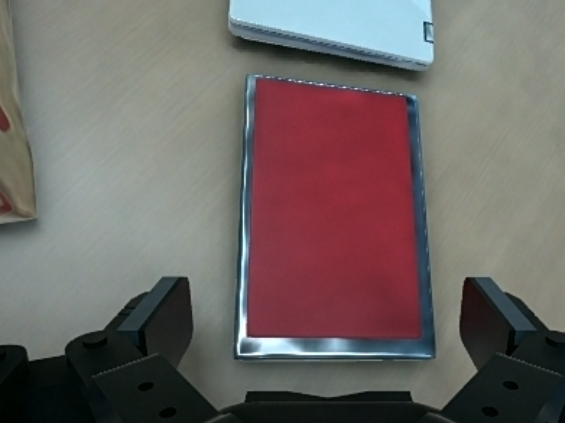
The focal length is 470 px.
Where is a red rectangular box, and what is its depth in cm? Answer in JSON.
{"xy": [338, 176], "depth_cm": 20.5}
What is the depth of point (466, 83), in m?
0.253
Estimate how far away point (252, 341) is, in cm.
17.8
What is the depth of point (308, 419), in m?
0.081
